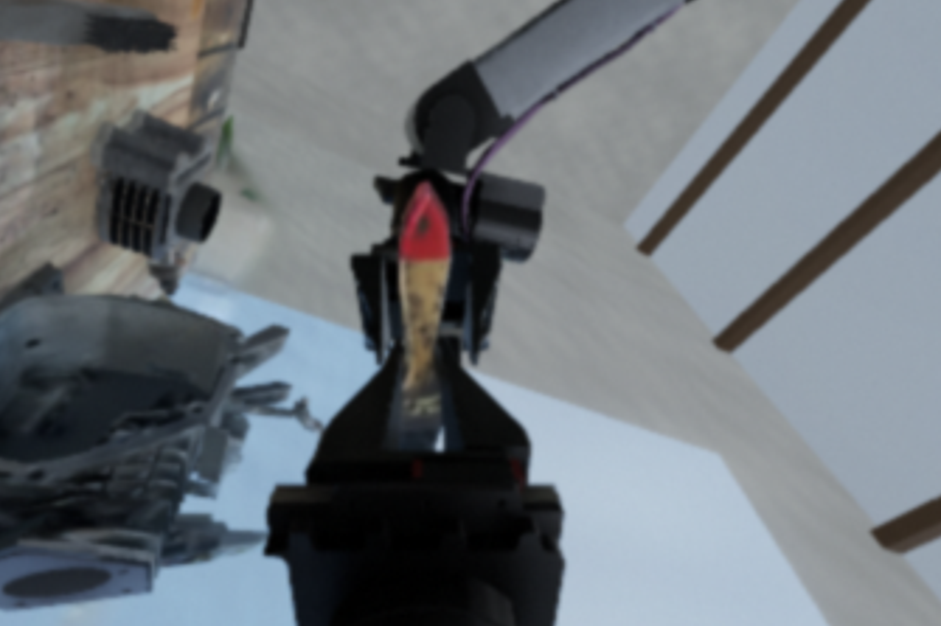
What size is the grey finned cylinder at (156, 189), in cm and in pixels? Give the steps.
True span ~ 14.2 cm
Endpoints: (153, 115), (159, 260)
Apparent span = sqrt((159 - 153)**2 + (260 - 115)**2) = 145 px
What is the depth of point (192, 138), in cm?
45.0
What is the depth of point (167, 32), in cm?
38.0
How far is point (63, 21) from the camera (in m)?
0.285
